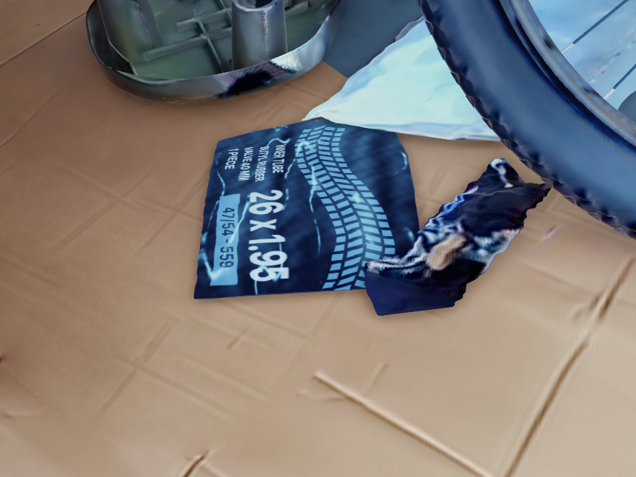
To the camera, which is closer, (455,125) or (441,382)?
(441,382)

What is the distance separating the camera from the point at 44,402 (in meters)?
0.487

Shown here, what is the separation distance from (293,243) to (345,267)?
53 mm

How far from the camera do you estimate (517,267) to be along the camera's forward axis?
1.761 feet

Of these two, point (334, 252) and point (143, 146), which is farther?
point (143, 146)

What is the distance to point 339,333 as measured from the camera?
1.663ft

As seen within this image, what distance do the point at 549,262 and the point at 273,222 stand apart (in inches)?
9.36

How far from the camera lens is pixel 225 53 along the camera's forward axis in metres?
0.780

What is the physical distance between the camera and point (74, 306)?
0.547 metres

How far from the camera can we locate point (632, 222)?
492 mm

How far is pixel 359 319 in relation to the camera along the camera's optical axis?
515 mm

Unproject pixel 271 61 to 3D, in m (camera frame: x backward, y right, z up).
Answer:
(-0.686, -0.050, 0.188)

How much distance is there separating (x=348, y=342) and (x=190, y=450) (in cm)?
14.2

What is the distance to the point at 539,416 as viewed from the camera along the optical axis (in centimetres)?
44.9

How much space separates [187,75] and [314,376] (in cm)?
43.0

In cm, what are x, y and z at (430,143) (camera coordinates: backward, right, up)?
(-64.8, 11.2, 9.5)

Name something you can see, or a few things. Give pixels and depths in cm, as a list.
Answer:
- crumpled black wrapper (488, 205): 55.1 cm
- bicycle wheel (489, 10): 48.2 cm

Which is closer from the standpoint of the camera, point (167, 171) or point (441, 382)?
point (441, 382)
